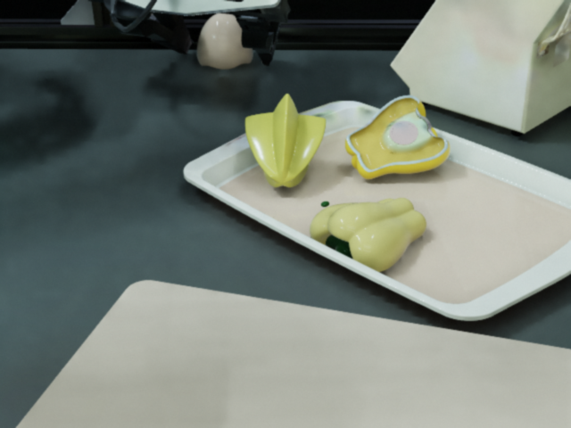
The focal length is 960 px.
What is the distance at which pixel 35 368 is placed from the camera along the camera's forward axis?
1.408 ft

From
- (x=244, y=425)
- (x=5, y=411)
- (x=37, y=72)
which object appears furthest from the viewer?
(x=37, y=72)

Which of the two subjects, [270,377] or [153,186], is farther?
[153,186]

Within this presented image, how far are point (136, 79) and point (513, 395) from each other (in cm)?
52.7

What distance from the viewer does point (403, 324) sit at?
0.885 ft

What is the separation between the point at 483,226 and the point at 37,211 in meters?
0.252

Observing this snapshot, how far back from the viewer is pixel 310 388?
9.73 inches

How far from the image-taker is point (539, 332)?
1.456ft

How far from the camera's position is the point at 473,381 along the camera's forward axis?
248mm

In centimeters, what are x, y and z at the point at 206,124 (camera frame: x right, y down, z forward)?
(-5.3, -6.1, 64.8)

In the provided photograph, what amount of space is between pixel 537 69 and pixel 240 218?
0.690 feet

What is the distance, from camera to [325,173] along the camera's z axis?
22.75 inches

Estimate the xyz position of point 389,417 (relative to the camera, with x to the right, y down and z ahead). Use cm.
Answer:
(2.6, 5.0, 23.7)

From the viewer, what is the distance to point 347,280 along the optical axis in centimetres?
48.4

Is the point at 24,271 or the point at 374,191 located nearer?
the point at 24,271

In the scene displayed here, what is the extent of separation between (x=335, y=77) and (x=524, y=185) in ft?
0.678

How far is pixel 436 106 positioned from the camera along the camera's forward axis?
0.665 metres

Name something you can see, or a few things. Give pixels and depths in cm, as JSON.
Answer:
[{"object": "yellow toy food", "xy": [270, 144], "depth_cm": 55.6}]
